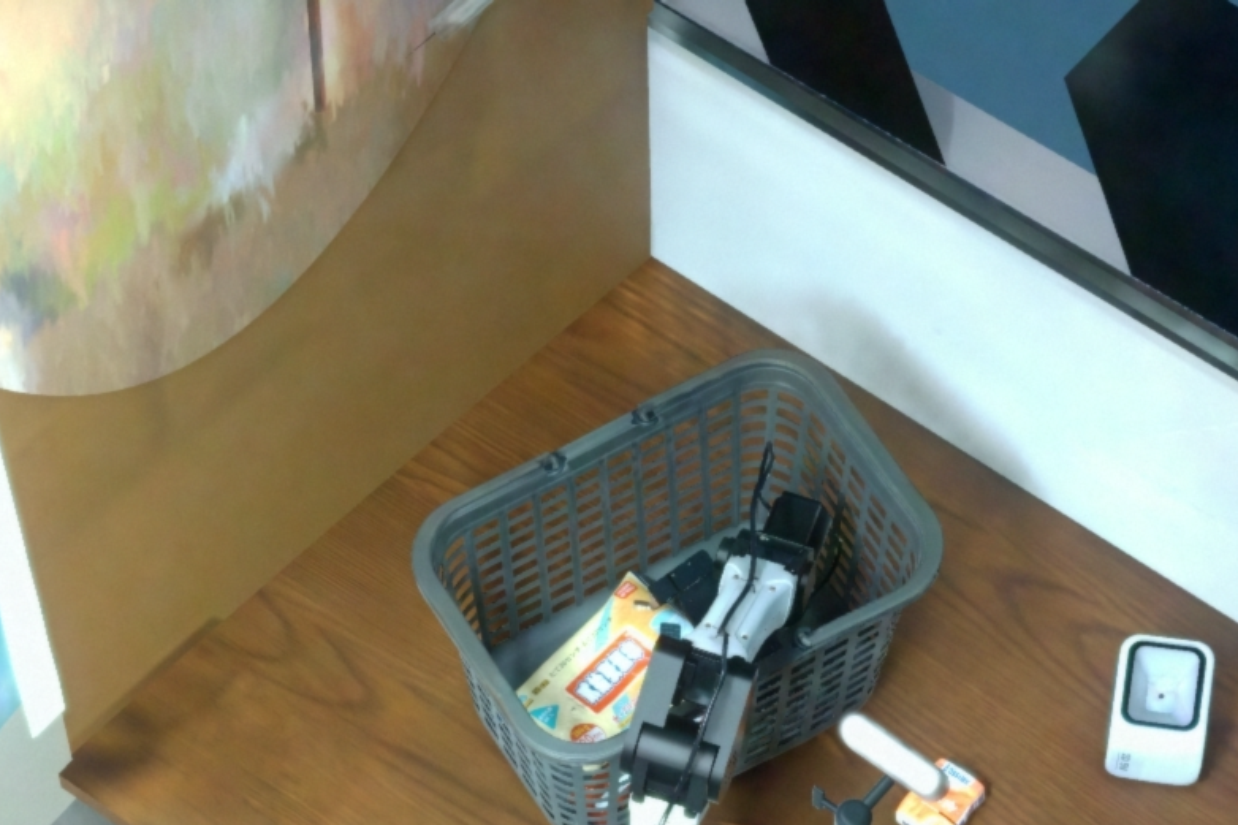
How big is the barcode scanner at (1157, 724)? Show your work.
True size: about 13.7 cm
Opposite edges: (1151, 781), (1168, 638)
Size in pixels = sqrt((1168 - 1151)^2 + (781 - 638)^2) = 144 px
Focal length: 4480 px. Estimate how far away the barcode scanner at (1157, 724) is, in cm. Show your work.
Distance = focal length * true size / size in pixels = 4480 * 13.7 / 144 = 426.2 cm
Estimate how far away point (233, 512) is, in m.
4.221
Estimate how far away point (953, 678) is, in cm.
429.1
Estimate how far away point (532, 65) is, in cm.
412.2
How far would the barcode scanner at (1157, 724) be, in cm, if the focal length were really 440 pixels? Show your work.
Distance = focal length * true size / size in pixels = 440 * 13.7 / 144 = 41.9 cm
